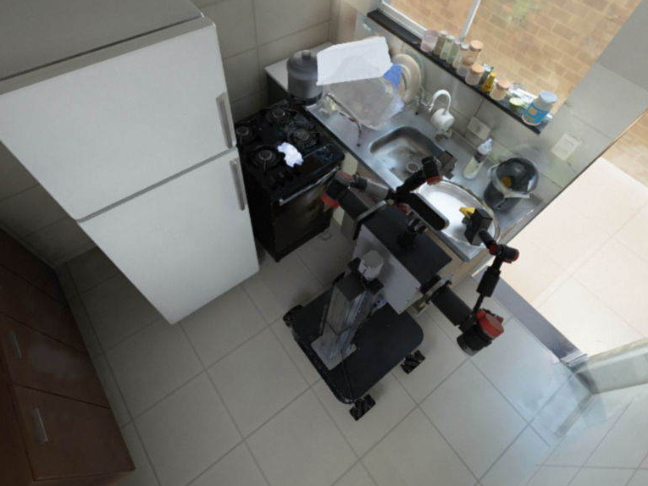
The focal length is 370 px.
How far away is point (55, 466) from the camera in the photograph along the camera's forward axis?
4.297 feet

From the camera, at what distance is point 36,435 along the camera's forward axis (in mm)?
1296

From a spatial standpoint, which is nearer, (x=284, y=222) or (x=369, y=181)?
(x=369, y=181)

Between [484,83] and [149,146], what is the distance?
157.7cm

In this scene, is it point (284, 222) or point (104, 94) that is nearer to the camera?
point (104, 94)

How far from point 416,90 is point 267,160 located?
925 mm

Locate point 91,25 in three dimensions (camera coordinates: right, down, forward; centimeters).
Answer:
(-65.4, -61.3, 97.2)

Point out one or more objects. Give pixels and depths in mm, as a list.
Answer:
- black waste bin [495,192]: 1810 mm
- white plastic box [357,63]: 1767 mm
- large white plate [415,81]: 1996 mm
- translucent container [377,94]: 1771 mm

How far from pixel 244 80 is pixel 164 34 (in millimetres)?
1411

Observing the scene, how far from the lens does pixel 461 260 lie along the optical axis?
1769mm

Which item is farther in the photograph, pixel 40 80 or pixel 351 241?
pixel 351 241

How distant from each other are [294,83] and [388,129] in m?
0.606

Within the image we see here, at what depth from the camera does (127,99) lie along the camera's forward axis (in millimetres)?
1020

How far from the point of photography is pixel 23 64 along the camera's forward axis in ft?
2.869

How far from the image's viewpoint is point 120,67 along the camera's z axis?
37.08 inches

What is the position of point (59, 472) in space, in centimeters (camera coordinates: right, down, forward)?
(-93.6, 80.9, 131.8)

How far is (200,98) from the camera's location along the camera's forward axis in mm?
1174

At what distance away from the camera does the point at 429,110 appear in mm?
1796
